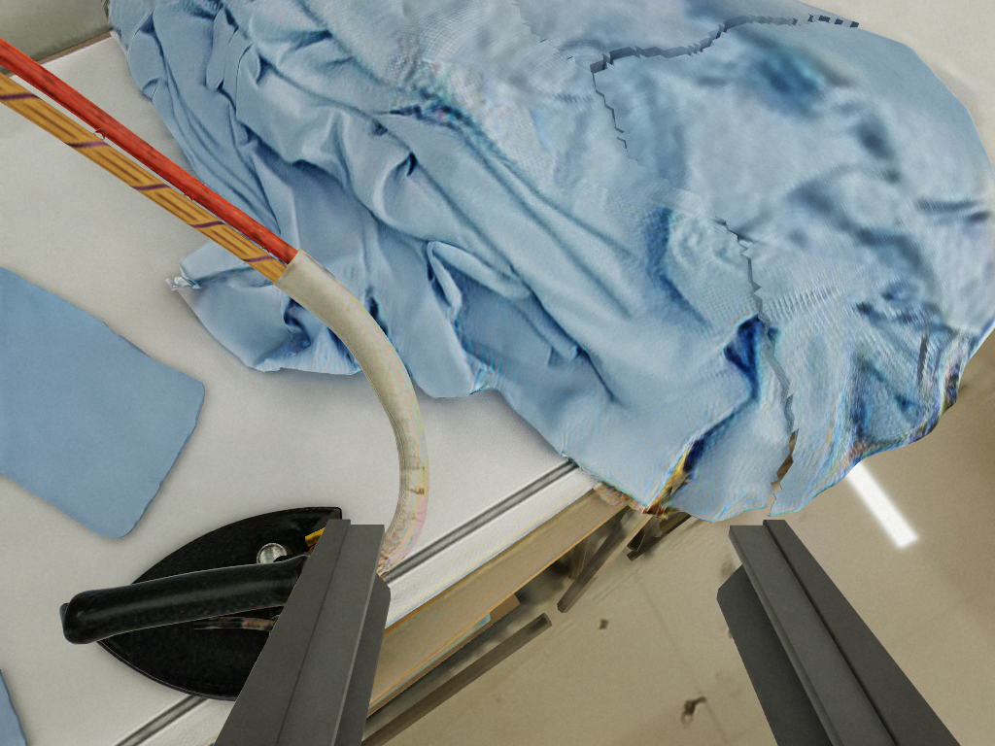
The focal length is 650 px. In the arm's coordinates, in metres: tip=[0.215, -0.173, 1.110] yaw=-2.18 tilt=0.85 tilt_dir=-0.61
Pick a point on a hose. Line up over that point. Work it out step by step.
Hose: pixel (403, 535)
Where the gripper would land: (502, 643)
Error right in the image ~ -0.076 m
Error up in the image ~ 0.049 m
Image right, in the arm's axes = (cos(yaw), sin(yaw)) = (cos(-2.18), sin(-2.18)) = (-0.572, -0.820)
Image up, in the arm's axes = (-sin(yaw), cos(yaw)) = (0.820, -0.572)
Move = error right * image right + error up * image up = -0.076 * (-0.572, -0.820) + 0.049 * (0.820, -0.572) = (0.084, 0.034) m
New position = tip + move = (0.215, -0.173) + (0.084, 0.034) = (0.299, -0.139) m
Distance to move = sqrt(0.084**2 + 0.034**2) = 0.091 m
Lined up before the move (within 0.02 m)? 0.091 >= 0.02, so no
